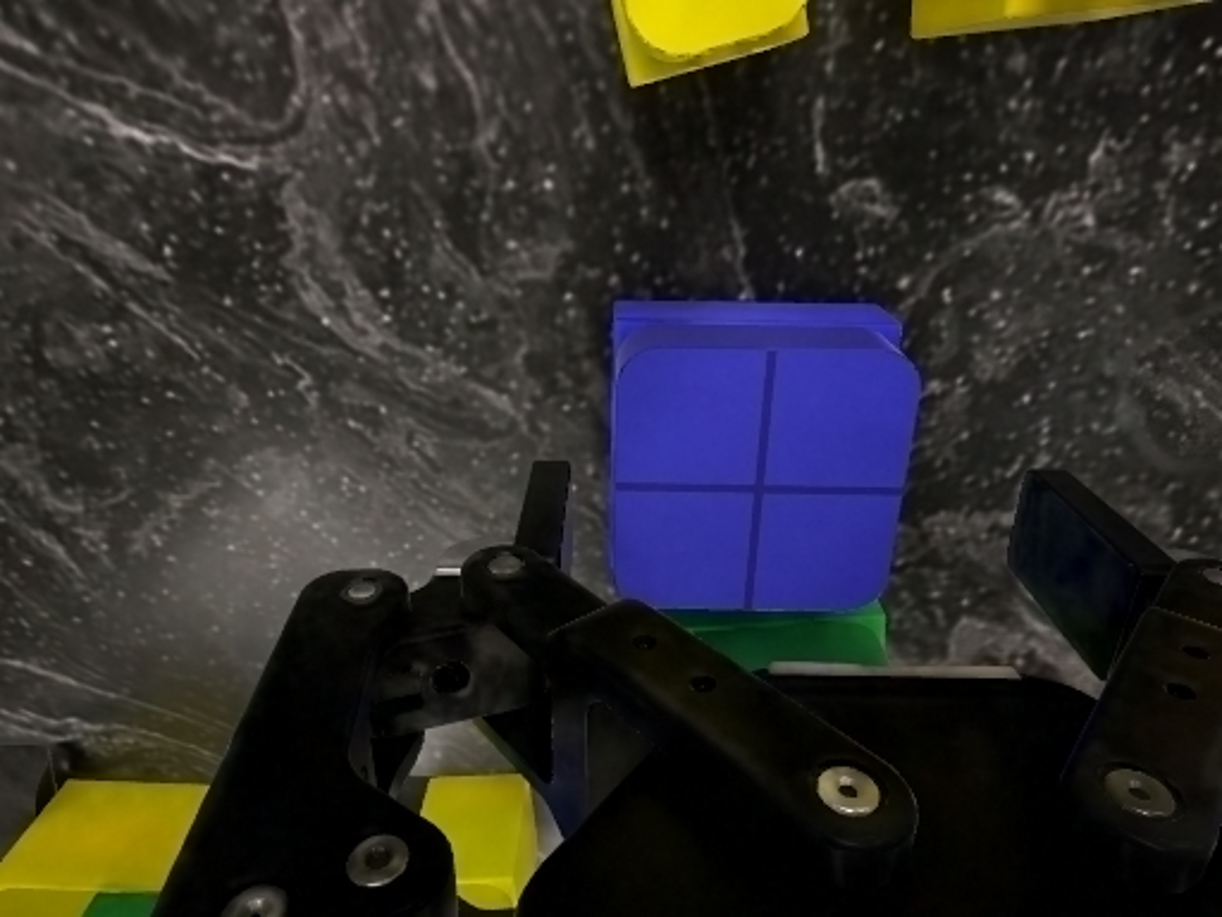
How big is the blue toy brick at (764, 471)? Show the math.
True span ≈ 6.9 cm
Edges: (762, 610), (767, 303)
Apparent span = √((767 - 762)² + (610 - 303)²) = 307 px
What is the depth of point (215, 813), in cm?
7.4
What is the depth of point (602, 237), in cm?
18.7
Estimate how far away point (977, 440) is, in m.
0.206
